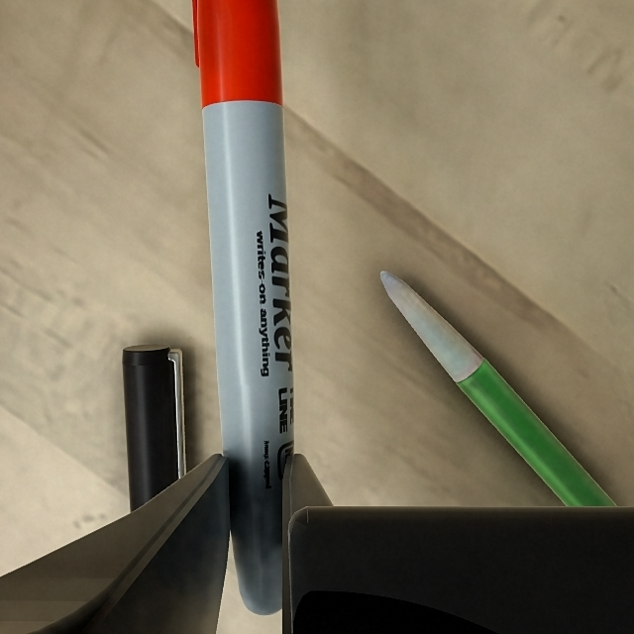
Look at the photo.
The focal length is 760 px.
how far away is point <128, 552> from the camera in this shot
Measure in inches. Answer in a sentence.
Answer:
Point <128, 552> lies at roughly 3.0 inches from the camera.
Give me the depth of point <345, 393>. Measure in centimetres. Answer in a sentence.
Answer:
The z-distance from the camera to point <345, 393> is 17.3 centimetres.
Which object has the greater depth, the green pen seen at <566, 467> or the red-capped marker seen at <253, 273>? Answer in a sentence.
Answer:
When the green pen seen at <566, 467> and the red-capped marker seen at <253, 273> are compared by camera distance, the farther is the green pen.
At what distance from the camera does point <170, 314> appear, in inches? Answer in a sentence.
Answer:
Seen from the camera, point <170, 314> lies at a depth of 6.7 inches.
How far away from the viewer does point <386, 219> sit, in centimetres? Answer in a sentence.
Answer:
Point <386, 219> appears at a camera distance of 16.9 centimetres.
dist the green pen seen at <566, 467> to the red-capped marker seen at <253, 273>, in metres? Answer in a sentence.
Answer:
The vector from the green pen seen at <566, 467> to the red-capped marker seen at <253, 273> has a length of 0.088 metres.
